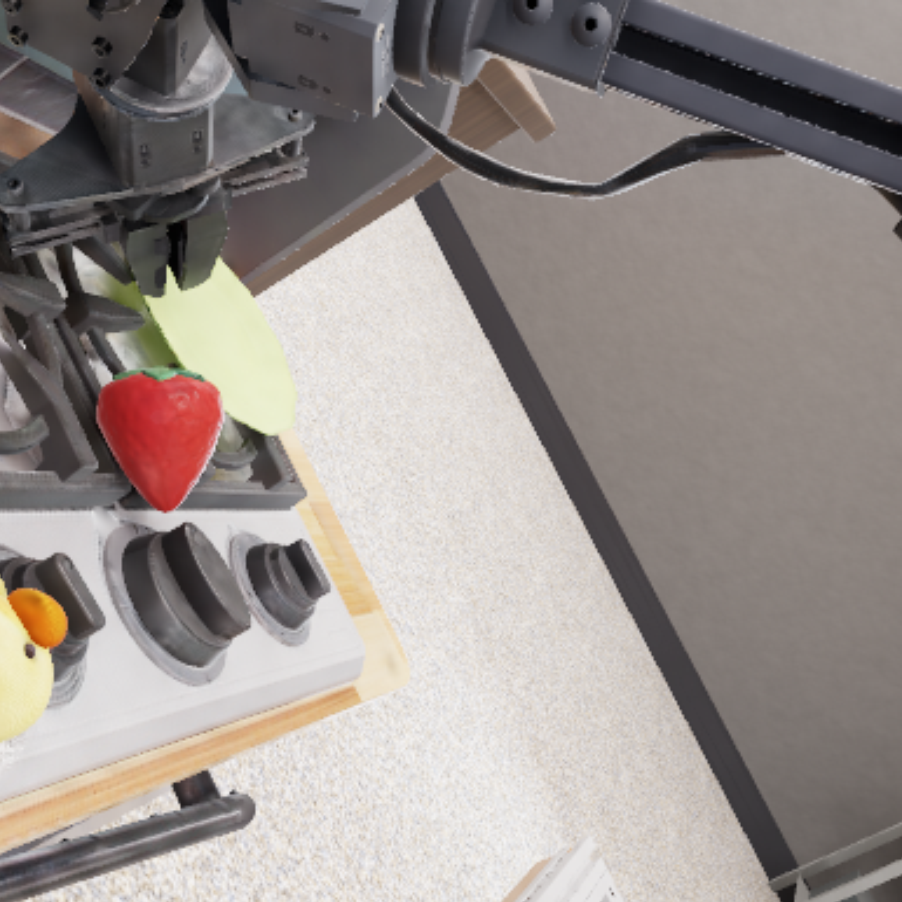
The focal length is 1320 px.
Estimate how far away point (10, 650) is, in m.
0.30
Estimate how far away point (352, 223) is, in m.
1.21
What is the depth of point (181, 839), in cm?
49.1
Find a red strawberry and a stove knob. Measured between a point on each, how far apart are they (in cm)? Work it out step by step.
Red strawberry: at (179, 408), depth ≈ 41.1 cm
Stove knob: at (205, 610), depth ≈ 42.0 cm
Offset across the image ≈ 6.3 cm
Depth offset = 42.0 − 41.1 = 0.9 cm
Straight-line distance = √(offset across the image² + depth offset²) = √(6.3² + 0.9²) = 6.4 cm
